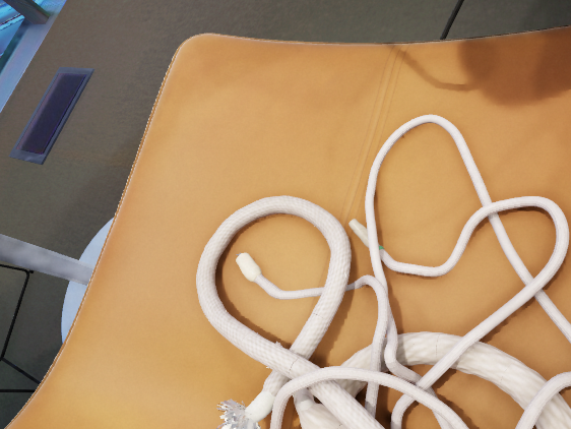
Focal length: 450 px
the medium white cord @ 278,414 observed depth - 25.3 cm
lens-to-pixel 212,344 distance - 33.9 cm
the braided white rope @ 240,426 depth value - 24.9 cm
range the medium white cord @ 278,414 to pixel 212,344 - 10.1 cm
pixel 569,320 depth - 22.2 cm
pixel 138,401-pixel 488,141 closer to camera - pixel 488,141
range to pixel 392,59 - 35.9 cm
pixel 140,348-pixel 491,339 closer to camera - pixel 491,339
